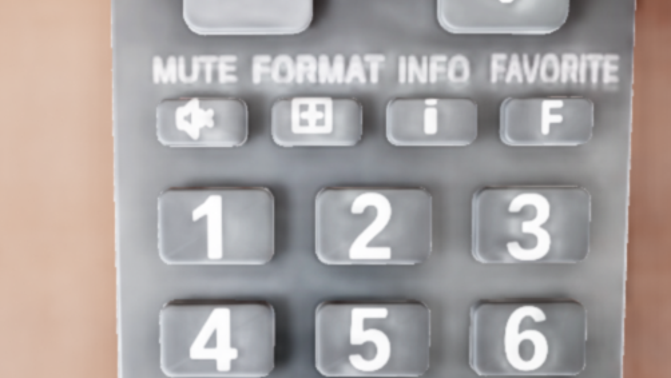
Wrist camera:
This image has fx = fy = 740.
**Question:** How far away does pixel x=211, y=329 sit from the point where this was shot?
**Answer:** 6.8 centimetres

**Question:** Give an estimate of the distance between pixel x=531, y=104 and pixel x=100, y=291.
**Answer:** 6.7 centimetres

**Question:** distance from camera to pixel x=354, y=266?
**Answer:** 6.9 centimetres

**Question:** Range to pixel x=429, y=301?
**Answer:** 7.0 centimetres

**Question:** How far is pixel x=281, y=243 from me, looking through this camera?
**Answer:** 6.9 centimetres

